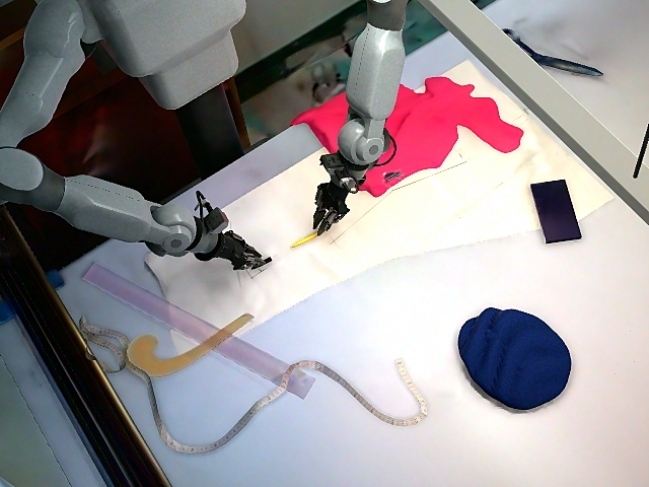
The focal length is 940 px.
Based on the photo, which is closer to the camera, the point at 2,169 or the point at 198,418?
the point at 2,169

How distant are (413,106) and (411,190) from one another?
0.244m

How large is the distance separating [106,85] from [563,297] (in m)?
1.304

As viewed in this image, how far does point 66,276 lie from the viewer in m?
2.224

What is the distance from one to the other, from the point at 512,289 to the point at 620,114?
0.549 meters

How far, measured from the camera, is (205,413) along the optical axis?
2.012 metres

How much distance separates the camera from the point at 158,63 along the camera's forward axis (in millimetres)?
1950

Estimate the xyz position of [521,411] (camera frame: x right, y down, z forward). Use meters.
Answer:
(0.405, 0.344, 1.937)

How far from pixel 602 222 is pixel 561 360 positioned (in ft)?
1.214

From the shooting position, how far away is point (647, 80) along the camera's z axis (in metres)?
2.318

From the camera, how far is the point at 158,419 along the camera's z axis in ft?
6.588

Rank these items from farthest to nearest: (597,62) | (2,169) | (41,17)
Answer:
(597,62), (41,17), (2,169)

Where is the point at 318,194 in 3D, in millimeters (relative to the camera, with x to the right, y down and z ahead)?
(-13, -111, 2129)

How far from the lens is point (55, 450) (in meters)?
2.008

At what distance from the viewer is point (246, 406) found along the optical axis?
201.0 centimetres

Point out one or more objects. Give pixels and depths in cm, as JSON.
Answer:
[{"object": "long dark rail", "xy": [85, 380], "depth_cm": 206.9}, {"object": "white pattern paper sheet", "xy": [482, 196], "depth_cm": 220.4}, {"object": "white tape measure", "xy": [223, 440], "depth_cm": 197.2}, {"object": "clear pinkish straight ruler", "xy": [155, 307], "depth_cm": 215.0}, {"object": "dark rectangular block", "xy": [563, 214], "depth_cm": 214.2}]

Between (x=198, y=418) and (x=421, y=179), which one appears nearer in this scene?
(x=198, y=418)

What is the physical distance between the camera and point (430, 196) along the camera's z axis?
2.220m
